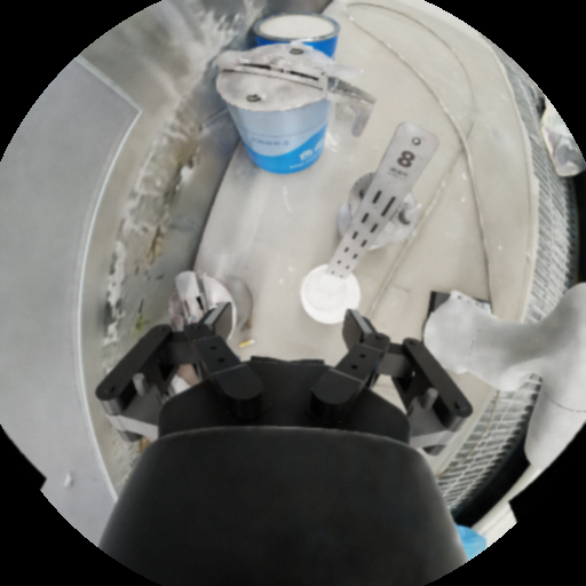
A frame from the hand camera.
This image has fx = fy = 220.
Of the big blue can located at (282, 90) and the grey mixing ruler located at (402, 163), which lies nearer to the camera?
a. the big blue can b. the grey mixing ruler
b.
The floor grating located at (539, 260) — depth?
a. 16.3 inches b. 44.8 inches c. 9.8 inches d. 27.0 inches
a.
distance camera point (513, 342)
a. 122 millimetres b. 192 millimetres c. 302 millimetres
b.
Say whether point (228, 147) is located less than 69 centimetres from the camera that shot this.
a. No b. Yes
b.
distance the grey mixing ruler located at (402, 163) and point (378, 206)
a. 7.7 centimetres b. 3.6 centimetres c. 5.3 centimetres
c.
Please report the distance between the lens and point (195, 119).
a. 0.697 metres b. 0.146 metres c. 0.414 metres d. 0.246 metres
d.
